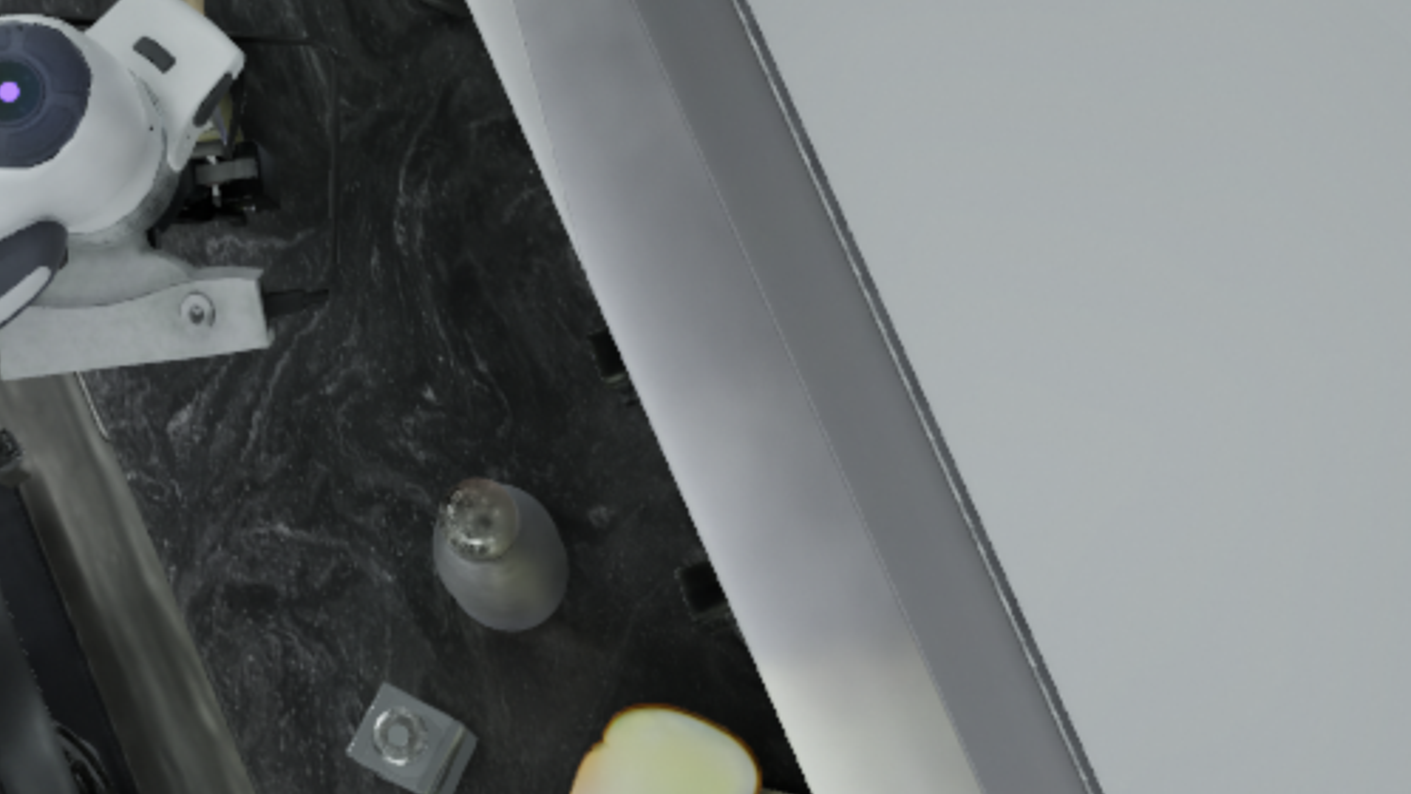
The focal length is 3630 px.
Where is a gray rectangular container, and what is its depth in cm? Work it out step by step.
Position in the image: (392, 750)
Edges: (394, 782), (433, 709)
Apparent span = √((433 − 394)² + (782 − 709)²) = 83 px
Real span ≈ 4.5 cm
Distance from the camera = focal length × real span / apparent span = 3630 × 4.5 / 83 = 196.8 cm
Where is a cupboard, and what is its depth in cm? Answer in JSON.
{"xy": [681, 248], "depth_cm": 91.9}
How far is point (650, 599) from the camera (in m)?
2.141
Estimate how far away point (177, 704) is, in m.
3.039
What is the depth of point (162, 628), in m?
3.048
